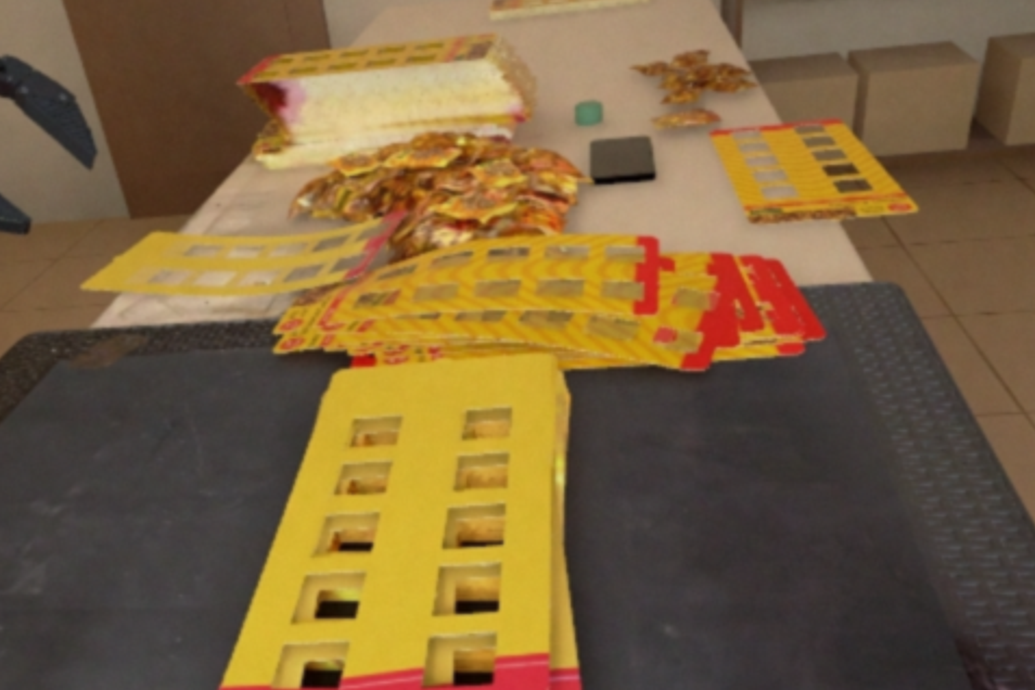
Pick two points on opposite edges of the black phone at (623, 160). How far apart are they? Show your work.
Physical span: about 7.4 cm
Edge pixels: (590, 163), (652, 158)
Apparent span = sqrt((652 - 590)^2 + (163 - 158)^2) = 62 px
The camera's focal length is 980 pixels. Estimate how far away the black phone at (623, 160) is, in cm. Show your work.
Depth = focal length * physical span / apparent span = 980 * 7.4 / 62 = 117.0 cm
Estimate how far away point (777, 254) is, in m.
0.925
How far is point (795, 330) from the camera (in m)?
0.757
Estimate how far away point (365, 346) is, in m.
0.802
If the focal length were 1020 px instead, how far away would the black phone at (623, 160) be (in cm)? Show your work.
Depth = focal length * physical span / apparent span = 1020 * 7.4 / 62 = 121.7 cm
